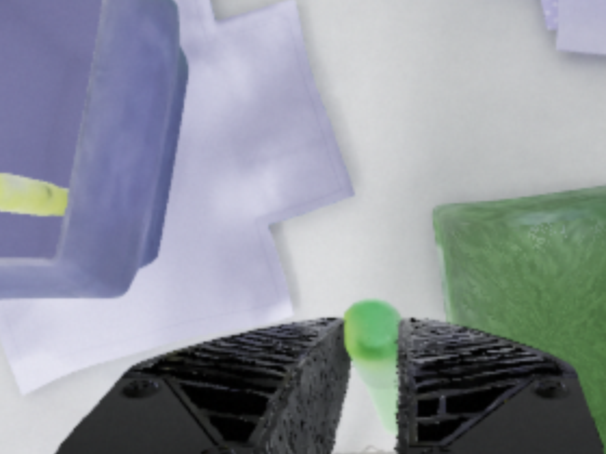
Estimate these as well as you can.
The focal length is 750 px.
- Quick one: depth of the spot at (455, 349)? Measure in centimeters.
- approx. 12.2 cm
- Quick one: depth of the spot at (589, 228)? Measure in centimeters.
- approx. 34.7 cm
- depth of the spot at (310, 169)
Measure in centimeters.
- approx. 37.5 cm
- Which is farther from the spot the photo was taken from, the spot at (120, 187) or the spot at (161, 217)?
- the spot at (161, 217)
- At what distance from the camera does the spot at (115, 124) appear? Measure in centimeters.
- approx. 31.1 cm
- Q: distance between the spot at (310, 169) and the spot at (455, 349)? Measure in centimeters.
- approx. 25.9 cm
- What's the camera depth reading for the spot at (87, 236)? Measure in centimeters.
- approx. 30.4 cm
